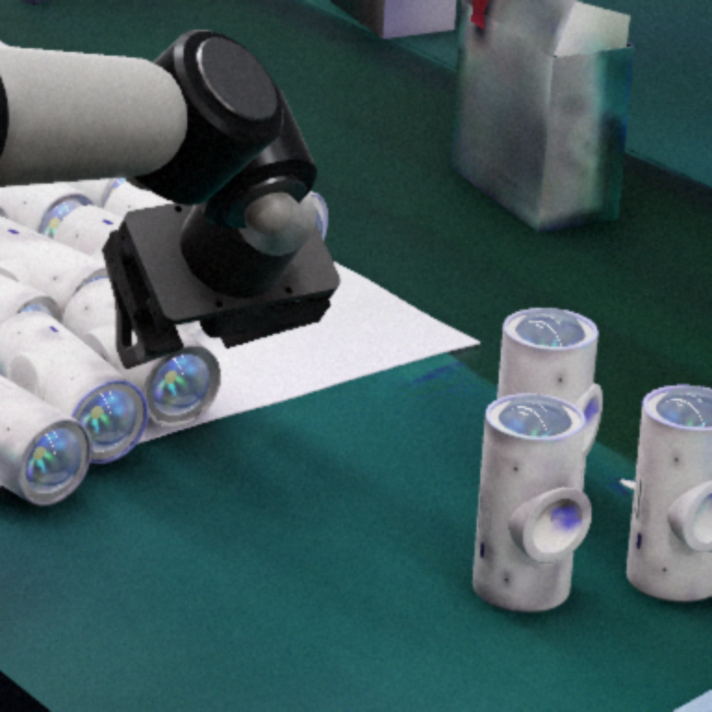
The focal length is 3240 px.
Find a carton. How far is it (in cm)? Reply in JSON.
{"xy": [555, 73], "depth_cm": 194.9}
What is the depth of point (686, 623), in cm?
157.2
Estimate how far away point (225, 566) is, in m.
1.61
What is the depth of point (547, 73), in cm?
195.2
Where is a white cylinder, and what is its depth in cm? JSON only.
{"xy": [518, 455], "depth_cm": 153.7}
